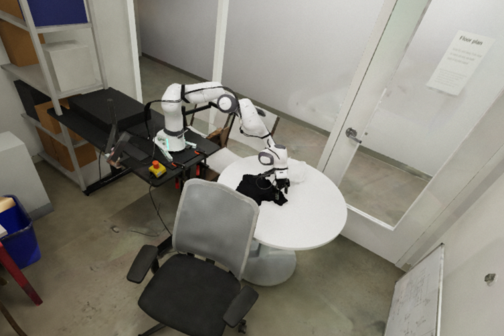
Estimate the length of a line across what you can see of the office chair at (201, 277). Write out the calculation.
True size ≈ 81.1 cm
Edge pixels: (169, 326), (254, 200)
Apparent size = √((254 − 169)² + (326 − 200)²) = 152 px
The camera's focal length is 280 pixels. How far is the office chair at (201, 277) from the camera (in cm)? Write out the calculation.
Depth = focal length × true size ÷ apparent size = 280 × 81.1 ÷ 152 = 149.4 cm
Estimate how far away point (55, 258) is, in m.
2.06
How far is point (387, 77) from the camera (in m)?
1.82
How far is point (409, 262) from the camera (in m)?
2.41
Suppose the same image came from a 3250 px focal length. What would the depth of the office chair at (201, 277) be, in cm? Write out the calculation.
Depth = focal length × true size ÷ apparent size = 3250 × 81.1 ÷ 152 = 1734.0 cm
